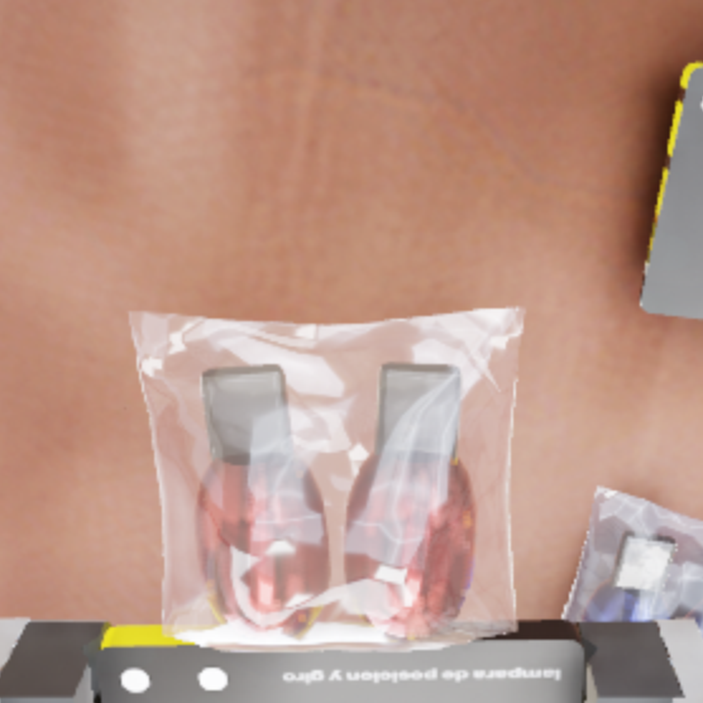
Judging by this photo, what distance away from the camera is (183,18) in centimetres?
17.3

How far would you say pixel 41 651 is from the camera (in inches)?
5.37

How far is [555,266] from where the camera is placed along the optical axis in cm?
18.5

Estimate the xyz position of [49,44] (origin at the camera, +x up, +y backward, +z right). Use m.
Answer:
(0.047, -0.175, -0.046)

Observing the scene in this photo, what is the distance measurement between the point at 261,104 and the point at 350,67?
0.01m

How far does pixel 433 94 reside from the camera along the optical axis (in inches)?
6.90

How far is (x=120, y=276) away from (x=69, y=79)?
3.3 centimetres

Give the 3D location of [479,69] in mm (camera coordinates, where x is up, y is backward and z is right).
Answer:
(43, -173, 20)

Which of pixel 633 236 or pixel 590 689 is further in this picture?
pixel 633 236

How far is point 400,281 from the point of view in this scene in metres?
0.19

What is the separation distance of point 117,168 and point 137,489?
58 mm

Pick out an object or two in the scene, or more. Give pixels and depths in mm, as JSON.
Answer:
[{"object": "packet", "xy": [375, 550], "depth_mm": 123}]

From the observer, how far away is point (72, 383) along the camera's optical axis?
197 mm

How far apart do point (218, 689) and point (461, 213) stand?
8.3 cm

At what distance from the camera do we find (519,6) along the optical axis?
0.17 m

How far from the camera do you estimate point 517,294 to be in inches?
7.37
